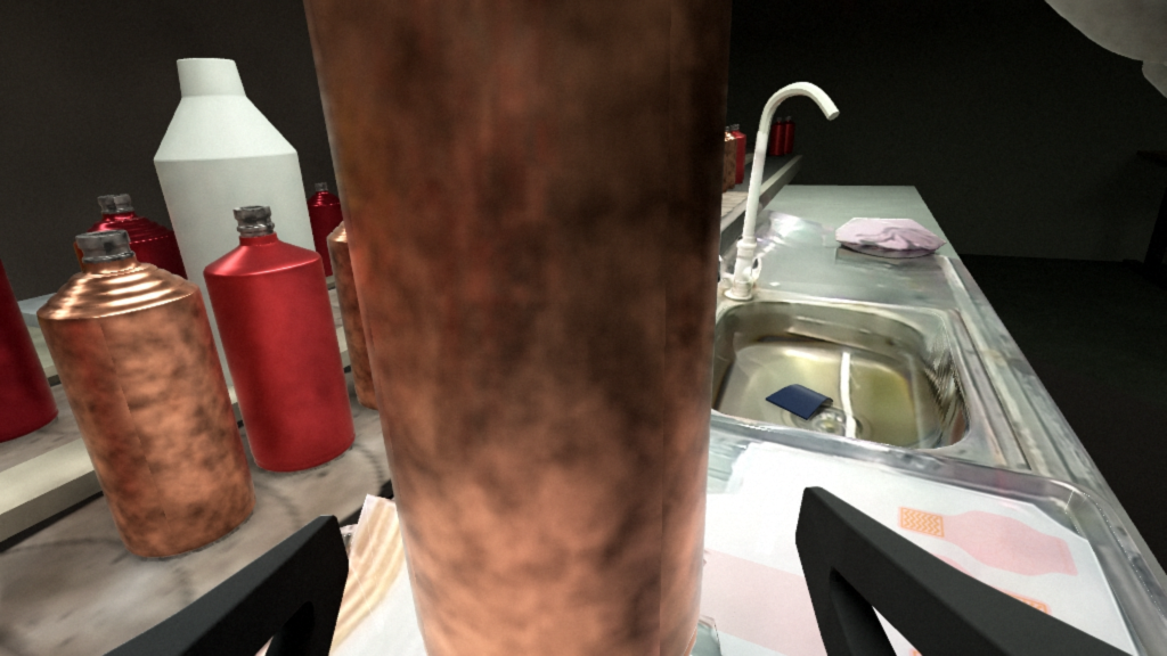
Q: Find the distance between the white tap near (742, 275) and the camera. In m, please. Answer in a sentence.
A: The white tap near (742, 275) is at a depth of 0.926 m.
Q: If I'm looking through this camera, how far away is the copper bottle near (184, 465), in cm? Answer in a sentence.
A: The depth of the copper bottle near (184, 465) is 36.1 cm.
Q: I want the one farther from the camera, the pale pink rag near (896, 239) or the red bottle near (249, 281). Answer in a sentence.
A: Ranking the pale pink rag near (896, 239) and the red bottle near (249, 281) by depth, the farther comes out as the pale pink rag.
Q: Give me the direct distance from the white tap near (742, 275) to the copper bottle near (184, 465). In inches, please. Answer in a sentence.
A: The vector from the white tap near (742, 275) to the copper bottle near (184, 465) has a length of 30.4 in.
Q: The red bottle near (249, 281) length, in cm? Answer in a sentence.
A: The overall length of the red bottle near (249, 281) works out to 20.4 cm.
